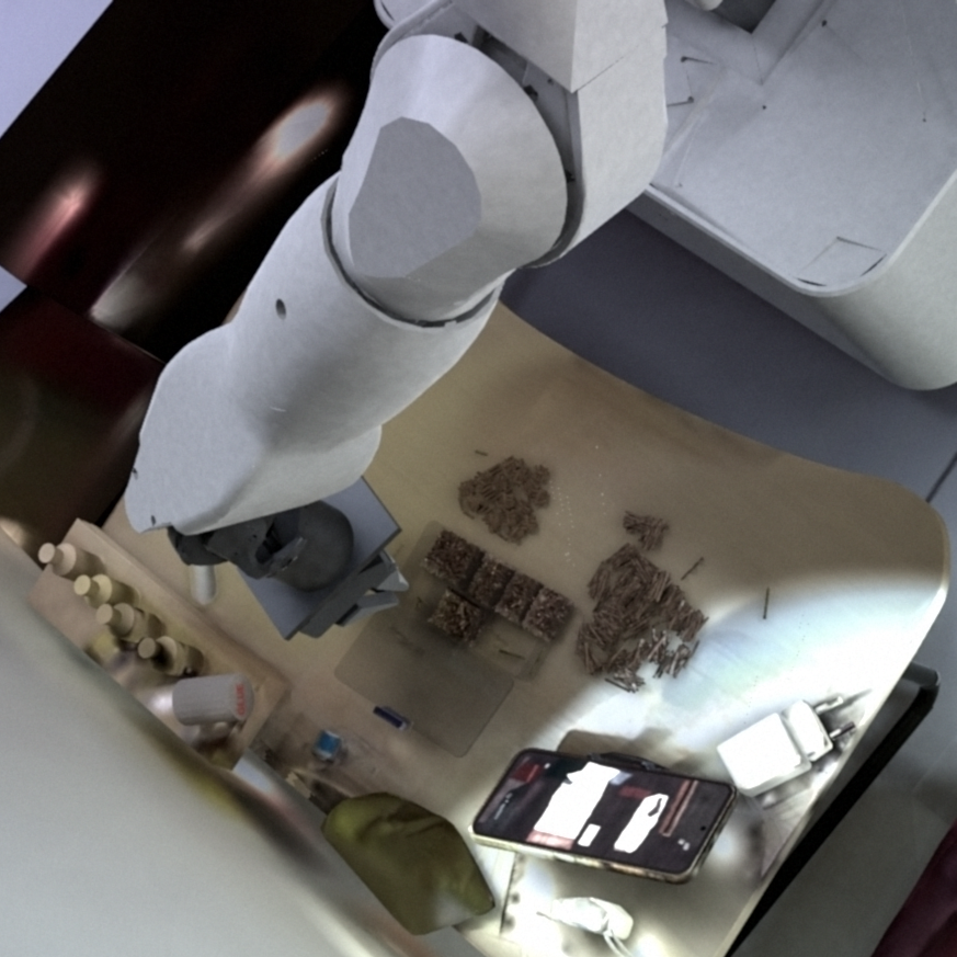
Please estimate how far the green cloth at x=417, y=852 lies from the small bottle at x=175, y=652.
A: 0.3 m
B: 0.5 m
C: 0.7 m
D: 0.2 m
D
Camera-to-phone at x=650, y=808 range?
A: 1.4 m
B: 2.5 m
C: 0.8 m
D: 0.4 m
A
Width of the white charger plug greater than 0.07 m?
A: Yes
B: No
B
At what distance from the camera does the small bottle at x=175, y=652 appear?
A: 1.6 m
B: 2.4 m
A
